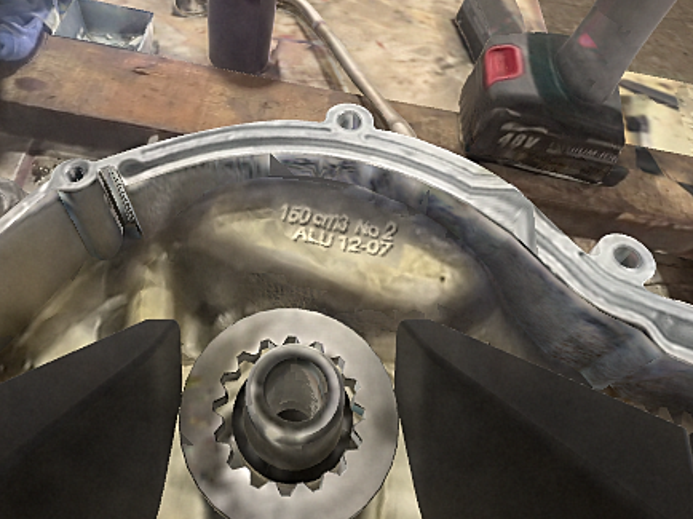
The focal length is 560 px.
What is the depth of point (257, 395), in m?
0.066
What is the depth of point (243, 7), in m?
0.373
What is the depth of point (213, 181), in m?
0.140
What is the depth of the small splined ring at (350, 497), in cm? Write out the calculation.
Real size: about 2.7 cm
Edge pixels: (178, 423), (398, 423)
Size in pixels = 398 - 178 = 220 px
Distance from the camera = focal length * real size / size in pixels = 560 * 2.7 / 220 = 6.9 cm
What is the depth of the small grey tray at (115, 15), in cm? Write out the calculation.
Real size: about 6.5 cm
Edge pixels: (64, 15), (153, 32)
Size in pixels = sqrt((153 - 64)^2 + (32 - 15)^2) = 91 px
Distance from the camera = focal length * real size / size in pixels = 560 * 6.5 / 91 = 40.0 cm
